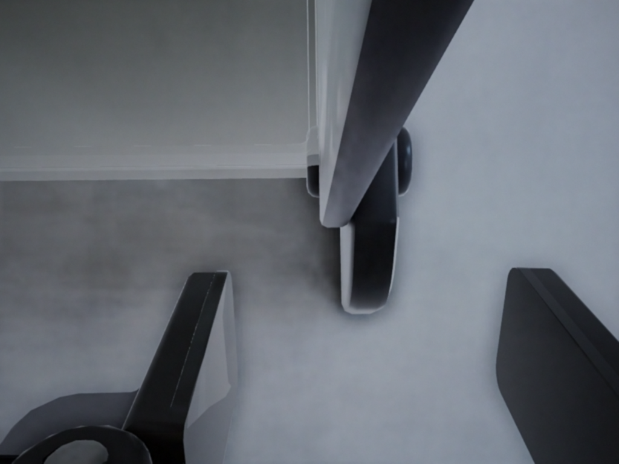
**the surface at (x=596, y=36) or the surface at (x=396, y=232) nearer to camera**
It looks like the surface at (x=396, y=232) is nearer.

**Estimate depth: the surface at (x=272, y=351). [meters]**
The depth is 0.116 m.

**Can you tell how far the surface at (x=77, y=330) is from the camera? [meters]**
Roughly 0.116 m.

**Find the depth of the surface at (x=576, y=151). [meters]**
0.120 m, roughly.

